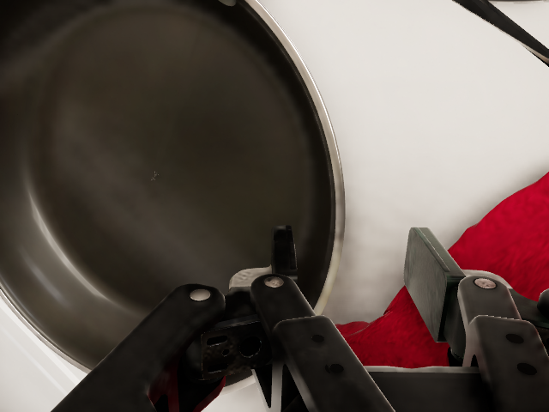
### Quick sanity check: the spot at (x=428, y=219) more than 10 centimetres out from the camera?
yes

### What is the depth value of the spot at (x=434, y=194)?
about 20.5 centimetres

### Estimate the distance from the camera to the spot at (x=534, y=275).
about 18.0 centimetres

